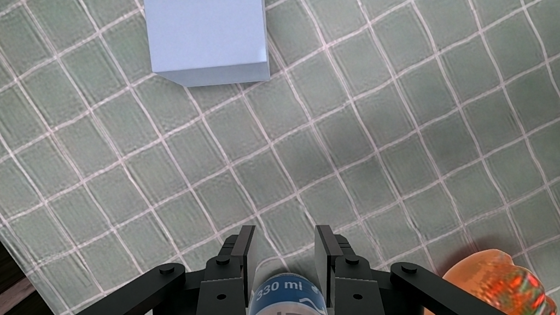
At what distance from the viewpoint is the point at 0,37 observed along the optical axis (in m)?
0.24

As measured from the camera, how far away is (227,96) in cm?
24.8

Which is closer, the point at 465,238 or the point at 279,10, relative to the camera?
the point at 279,10

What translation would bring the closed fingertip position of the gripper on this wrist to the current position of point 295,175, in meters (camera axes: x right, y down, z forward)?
(0.010, -0.030, 0.109)

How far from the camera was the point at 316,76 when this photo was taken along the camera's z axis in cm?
24.7

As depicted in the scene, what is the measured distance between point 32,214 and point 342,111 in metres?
0.28

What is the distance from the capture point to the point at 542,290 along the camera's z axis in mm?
211

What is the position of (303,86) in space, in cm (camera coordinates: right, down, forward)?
(2.0, -5.8, 24.8)

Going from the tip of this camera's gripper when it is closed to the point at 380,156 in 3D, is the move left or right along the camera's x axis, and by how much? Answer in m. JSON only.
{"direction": "right", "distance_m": 0.082}

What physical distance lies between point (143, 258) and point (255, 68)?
19.4cm

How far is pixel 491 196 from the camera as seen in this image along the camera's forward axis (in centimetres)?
25.9

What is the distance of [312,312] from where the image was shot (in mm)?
212

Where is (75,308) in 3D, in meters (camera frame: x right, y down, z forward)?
(-0.185, 0.136, 0.273)

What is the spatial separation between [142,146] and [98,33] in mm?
95

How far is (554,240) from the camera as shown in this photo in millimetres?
264

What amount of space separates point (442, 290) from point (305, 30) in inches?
8.16

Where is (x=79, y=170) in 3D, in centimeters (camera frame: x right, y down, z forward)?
(-16.9, 1.1, 25.4)

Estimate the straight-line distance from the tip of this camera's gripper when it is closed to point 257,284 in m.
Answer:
0.14

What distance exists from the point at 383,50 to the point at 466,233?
17.4 cm

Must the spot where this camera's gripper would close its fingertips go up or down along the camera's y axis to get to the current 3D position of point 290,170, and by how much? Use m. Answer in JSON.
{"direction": "up", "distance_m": 0.034}

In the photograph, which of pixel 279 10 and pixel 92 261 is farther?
pixel 92 261

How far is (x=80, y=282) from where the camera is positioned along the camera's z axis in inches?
10.60

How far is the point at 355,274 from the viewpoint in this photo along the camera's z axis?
10.1cm

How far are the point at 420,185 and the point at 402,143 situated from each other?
1.56 inches
